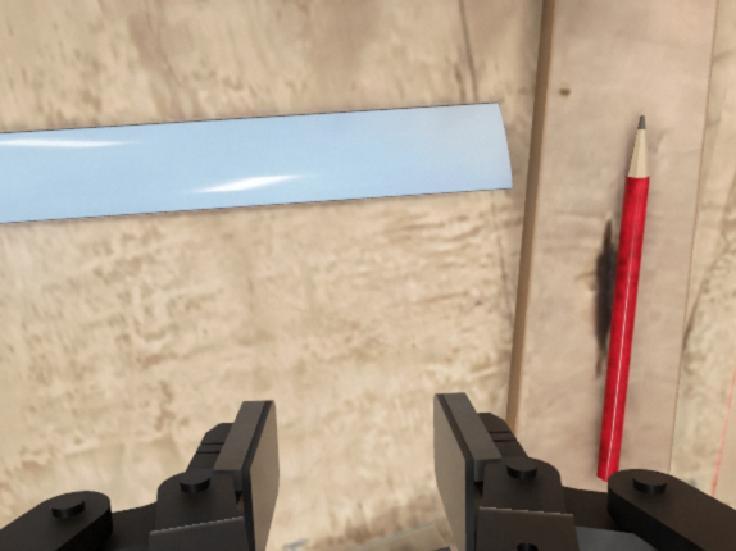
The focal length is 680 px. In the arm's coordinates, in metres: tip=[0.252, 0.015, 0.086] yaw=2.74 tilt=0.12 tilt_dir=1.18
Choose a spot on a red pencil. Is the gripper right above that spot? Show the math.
Red pencil: pixel (623, 300)
Where the gripper would land: (346, 258)
Error right in the picture ≈ 0.114 m
Error up in the picture ≈ -0.015 m
Picture right, in the arm's axes = (cos(yaw), sin(yaw)) = (cos(2.74), sin(2.74)) = (-0.920, 0.391)
Picture up, in the arm's axes = (-sin(yaw), cos(yaw)) = (-0.391, -0.920)
Move = error right × picture right + error up × picture up = 0.114 × (-0.920, 0.391) + (-0.015) × (-0.391, -0.920) = (-0.099, 0.058) m
Goal = tip + move = (0.252, 0.015) + (-0.099, 0.058) = (0.153, 0.073) m
Distance to move = √((-0.099)² + 0.058²) = 0.115 m
Lined up (within 0.02 m)? 0.115 ≥ 0.02, so no
